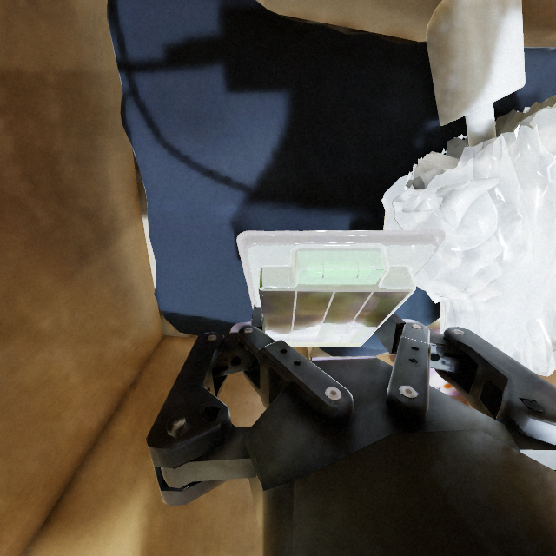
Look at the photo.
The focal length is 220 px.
Say the depth of the clear plastic pack near (321, 288). Reply in plain English.
Around 4.2 inches.
how far the spot at (185, 124) from the clear plastic pack near (321, 288)
Reply in plain English.
Estimated: 5.9 inches.
Compute the depth of the spot at (141, 462) in camera coordinates. Reply in plain English.
I'd say 6.5 inches.
Is the distance from the camera to the spot at (547, 416) smaller than the distance from the camera to the spot at (368, 29)? (Y/N)
Y
depth from camera for the spot at (267, 185)
Reply in plain English.
Around 6.6 inches.
13 inches: is the spot at (249, 188) farther than that from the camera? (Y/N)
N
Find the depth of the spot at (185, 124). Reply in plain English.
About 6.0 inches from the camera.
Please tell me the depth of the spot at (36, 533) as seen from the camera. Reply in plain English.
I'd say 5.1 inches.
